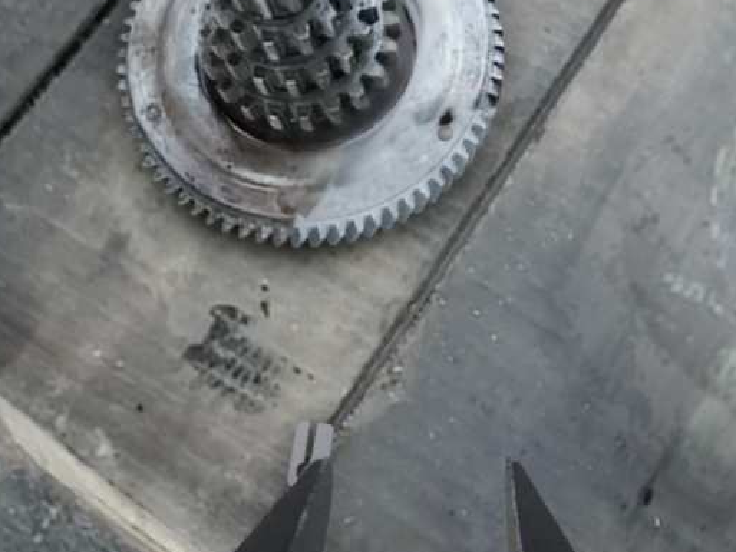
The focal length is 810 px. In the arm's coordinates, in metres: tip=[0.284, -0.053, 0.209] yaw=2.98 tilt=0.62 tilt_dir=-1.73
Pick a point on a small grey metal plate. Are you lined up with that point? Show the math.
Small grey metal plate: pixel (303, 429)
Where the gripper would land, going straight down: (443, 455)
Offset right in the picture ≈ -0.041 m
Offset up in the picture ≈ 0.007 m
Picture right, in the arm's axes = (cos(yaw), sin(yaw)) = (cos(2.98), sin(2.98)) = (-0.987, 0.161)
Picture up, in the arm's axes = (-sin(yaw), cos(yaw)) = (-0.161, -0.987)
Move = offset right · picture right + offset up · picture up = -0.041 · (-0.987, 0.161) + 0.007 · (-0.161, -0.987) = (0.039, -0.014) m
Target = tip + move = (0.284, -0.053) + (0.039, -0.014) = (0.323, -0.067) m
Distance to move = √(0.039² + (-0.014)²) = 0.041 m
Lined up (within 0.02 m)? 0.041 ≥ 0.02, so no
